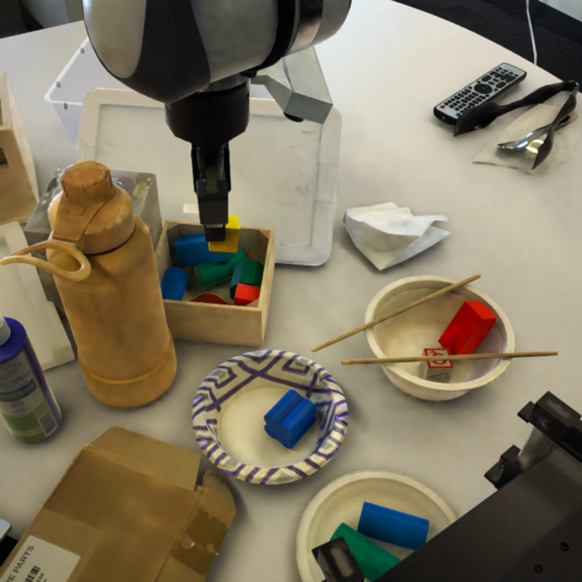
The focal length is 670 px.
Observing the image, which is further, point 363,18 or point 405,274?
point 363,18

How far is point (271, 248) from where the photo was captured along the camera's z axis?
776 millimetres

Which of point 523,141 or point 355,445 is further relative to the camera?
point 523,141

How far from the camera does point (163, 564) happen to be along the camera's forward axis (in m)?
0.54

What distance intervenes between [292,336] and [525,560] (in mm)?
379

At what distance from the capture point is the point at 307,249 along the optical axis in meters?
0.83

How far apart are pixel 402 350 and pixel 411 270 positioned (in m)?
0.13

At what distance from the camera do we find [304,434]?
665 millimetres

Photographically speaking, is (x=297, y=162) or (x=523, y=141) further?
(x=523, y=141)

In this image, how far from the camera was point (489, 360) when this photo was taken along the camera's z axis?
71.1 centimetres

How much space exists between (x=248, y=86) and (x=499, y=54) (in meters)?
0.80

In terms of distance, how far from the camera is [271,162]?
0.85 metres

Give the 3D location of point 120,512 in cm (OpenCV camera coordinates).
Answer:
(-14.4, 18.7, 56.8)

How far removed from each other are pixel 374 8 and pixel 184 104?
0.92 metres

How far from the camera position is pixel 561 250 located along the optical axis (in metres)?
0.87

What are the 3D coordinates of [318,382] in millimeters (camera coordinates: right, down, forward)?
(28, 93, 683)

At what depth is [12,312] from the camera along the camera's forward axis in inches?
30.06

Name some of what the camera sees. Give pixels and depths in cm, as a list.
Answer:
- white crumpled tissue (379, 242): 83.5 cm
- blue block (292, 408): 65.6 cm
- tan water bottle (119, 345): 61.9 cm
